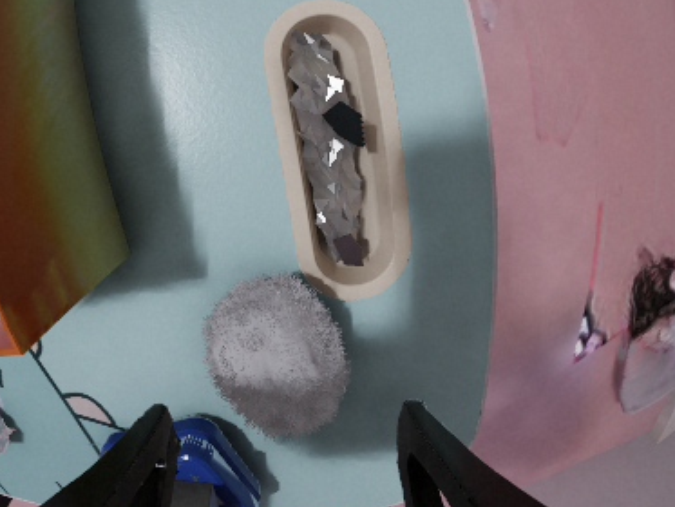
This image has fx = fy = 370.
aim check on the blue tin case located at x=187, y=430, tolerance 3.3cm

No

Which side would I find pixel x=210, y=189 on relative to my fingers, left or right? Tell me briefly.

Left.

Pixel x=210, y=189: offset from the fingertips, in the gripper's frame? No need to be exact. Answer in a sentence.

It's 2cm to the left, 5cm up and 6cm forward.

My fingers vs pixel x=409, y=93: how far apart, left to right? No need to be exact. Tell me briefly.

For pixel x=409, y=93: 4cm to the right.

